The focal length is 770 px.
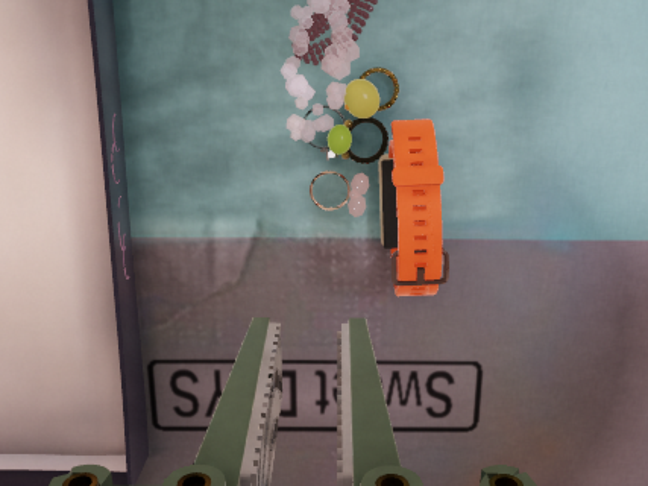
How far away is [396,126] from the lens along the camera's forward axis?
302 millimetres

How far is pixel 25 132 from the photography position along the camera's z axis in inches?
13.33

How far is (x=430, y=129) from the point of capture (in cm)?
29.9

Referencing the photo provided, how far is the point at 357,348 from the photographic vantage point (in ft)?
0.628

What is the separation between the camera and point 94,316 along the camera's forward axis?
1.211ft

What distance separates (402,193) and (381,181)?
0.048 metres

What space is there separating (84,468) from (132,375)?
0.747ft

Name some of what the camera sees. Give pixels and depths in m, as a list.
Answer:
- pale pink bead bracelet [331, 66]: 0.316 m
- yellow jewelry [366, 94]: 0.321 m
- orange smartwatch [410, 257]: 0.292 m
- pink ring [354, 210]: 0.345 m

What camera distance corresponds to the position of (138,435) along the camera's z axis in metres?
0.377

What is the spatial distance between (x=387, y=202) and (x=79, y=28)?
14.9 cm

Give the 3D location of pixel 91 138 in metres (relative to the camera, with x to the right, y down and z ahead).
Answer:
(-0.102, -0.046, 0.339)

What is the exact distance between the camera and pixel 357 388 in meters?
0.174

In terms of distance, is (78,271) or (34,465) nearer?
(78,271)

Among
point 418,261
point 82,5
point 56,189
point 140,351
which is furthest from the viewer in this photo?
point 140,351

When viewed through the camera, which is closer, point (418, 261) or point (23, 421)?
point (418, 261)

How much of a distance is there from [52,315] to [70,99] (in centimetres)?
10.5

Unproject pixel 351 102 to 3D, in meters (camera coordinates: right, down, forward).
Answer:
(0.012, -0.059, 0.323)

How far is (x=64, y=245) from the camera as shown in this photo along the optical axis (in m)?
0.357
